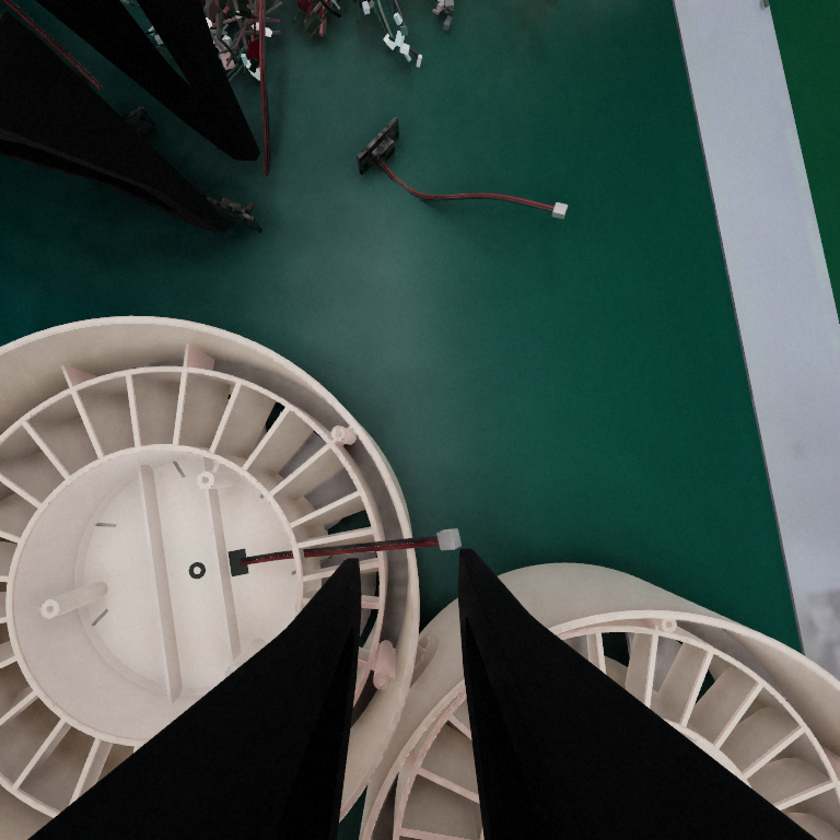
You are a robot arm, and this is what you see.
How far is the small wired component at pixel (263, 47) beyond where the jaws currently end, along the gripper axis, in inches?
About 5in.

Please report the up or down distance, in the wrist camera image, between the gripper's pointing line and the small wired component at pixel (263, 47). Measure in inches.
5in up.

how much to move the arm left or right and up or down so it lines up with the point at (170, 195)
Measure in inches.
3in to the left / 3in up.

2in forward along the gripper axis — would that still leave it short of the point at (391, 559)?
No.

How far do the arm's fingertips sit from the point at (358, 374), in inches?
About 4in.

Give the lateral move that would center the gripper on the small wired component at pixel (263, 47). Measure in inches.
2in to the left.

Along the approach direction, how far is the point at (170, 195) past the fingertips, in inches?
About 3in.

